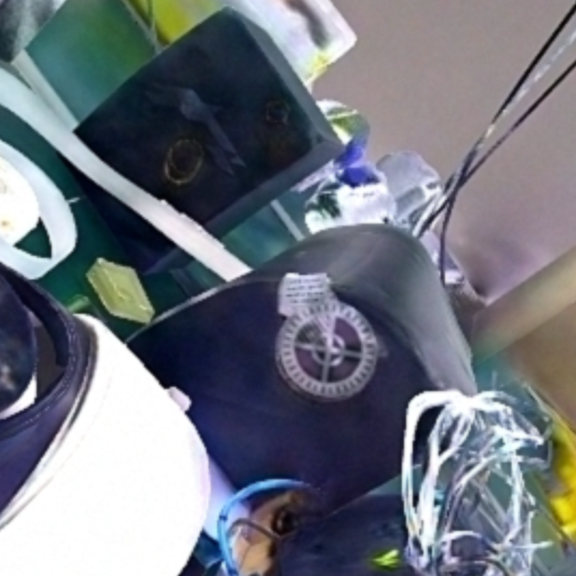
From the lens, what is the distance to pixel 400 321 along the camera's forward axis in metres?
0.635

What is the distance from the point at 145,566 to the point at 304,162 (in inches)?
19.50

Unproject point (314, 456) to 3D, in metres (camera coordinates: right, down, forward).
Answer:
(0.019, 0.121, 0.649)

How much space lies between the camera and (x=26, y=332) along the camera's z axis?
30.4 cm

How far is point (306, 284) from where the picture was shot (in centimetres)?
62.3

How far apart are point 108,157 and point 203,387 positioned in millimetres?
246

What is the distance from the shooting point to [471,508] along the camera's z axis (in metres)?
0.659

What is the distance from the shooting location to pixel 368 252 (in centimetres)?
72.9

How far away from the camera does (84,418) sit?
0.940ft

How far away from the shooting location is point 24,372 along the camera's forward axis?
11.58 inches

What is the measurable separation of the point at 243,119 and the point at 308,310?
19.7 cm

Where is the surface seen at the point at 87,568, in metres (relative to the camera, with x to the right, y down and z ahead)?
(-0.063, 0.088, 0.288)

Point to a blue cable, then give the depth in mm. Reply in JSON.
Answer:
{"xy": [222, 531], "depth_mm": 543}

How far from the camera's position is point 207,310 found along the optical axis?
646 millimetres
